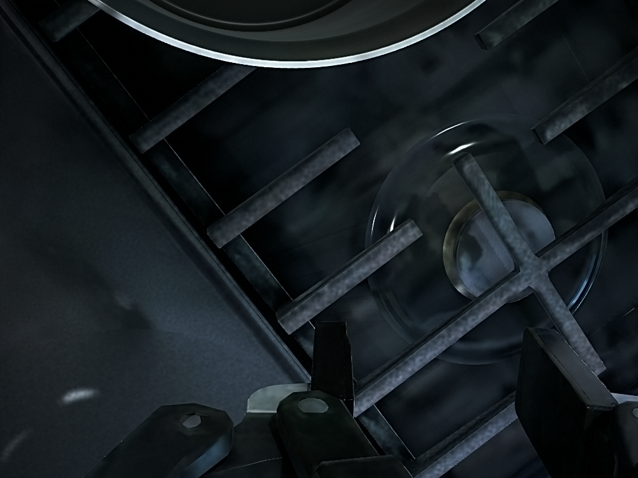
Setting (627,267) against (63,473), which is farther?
(627,267)

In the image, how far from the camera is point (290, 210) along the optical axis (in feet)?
1.332

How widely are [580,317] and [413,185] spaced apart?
0.145 m

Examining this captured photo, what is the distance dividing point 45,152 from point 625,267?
1.124ft

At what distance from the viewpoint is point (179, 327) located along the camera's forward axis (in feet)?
1.185

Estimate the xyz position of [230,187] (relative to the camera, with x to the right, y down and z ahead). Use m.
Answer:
(-0.048, -0.028, 0.397)

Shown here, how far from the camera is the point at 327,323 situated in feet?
0.525

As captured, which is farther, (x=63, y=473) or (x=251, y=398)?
(x=63, y=473)

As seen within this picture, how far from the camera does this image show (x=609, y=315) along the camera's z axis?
1.509 ft

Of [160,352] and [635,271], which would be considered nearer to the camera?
[160,352]

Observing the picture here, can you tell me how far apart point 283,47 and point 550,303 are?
0.236 metres

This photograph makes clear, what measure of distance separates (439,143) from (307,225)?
8.7 centimetres

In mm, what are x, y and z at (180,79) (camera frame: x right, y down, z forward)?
(-72, -83, 379)

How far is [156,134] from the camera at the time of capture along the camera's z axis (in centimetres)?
33.4

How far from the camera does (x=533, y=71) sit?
414 mm

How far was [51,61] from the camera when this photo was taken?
0.320 meters

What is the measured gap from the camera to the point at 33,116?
1.071 ft

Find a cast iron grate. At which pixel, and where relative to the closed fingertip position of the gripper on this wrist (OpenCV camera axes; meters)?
[74,45], offset (-0.138, -0.118, 0.169)
